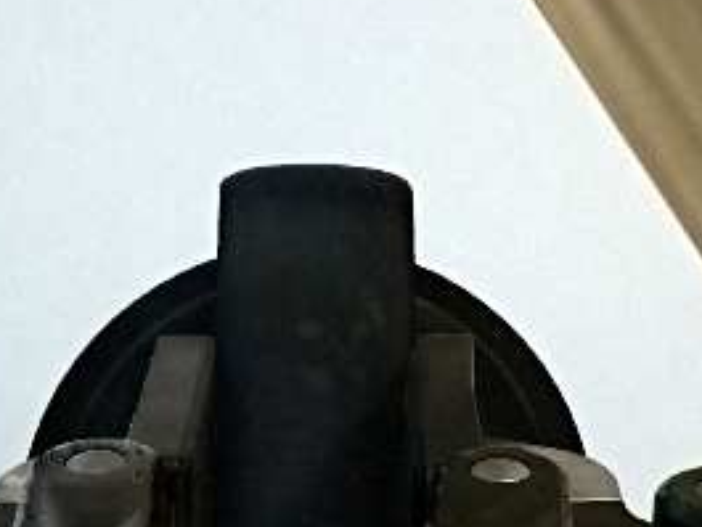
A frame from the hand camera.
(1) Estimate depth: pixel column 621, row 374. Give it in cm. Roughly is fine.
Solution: The camera is separated from pixel column 621, row 374 by 41 centimetres.
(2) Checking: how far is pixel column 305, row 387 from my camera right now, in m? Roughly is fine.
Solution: From where the picture was taken, pixel column 305, row 387 is about 0.18 metres away.
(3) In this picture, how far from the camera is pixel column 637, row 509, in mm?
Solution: Along the camera's viewing axis, pixel column 637, row 509 is 400 millimetres out.
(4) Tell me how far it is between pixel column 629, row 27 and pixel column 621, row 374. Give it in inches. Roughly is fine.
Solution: Pixel column 629, row 27 and pixel column 621, row 374 are 33 inches apart.
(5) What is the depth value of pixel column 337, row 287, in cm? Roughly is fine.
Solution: In this image, the depth of pixel column 337, row 287 is roughly 19 centimetres.
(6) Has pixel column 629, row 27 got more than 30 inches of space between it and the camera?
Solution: Yes
